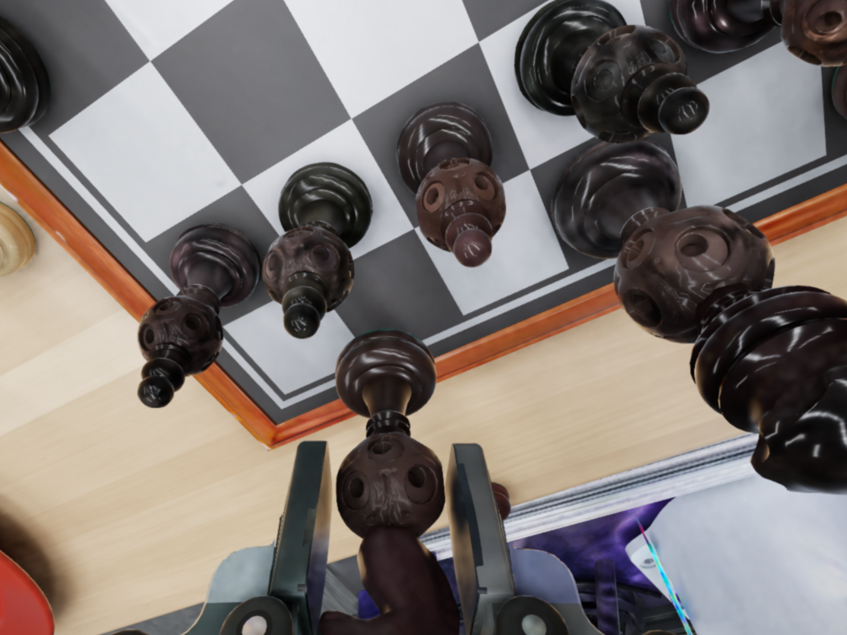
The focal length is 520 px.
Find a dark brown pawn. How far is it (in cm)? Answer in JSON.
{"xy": [474, 195], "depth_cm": 10.8}
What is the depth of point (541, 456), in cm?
26.4
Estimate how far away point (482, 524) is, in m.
0.102
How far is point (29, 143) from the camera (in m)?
0.153
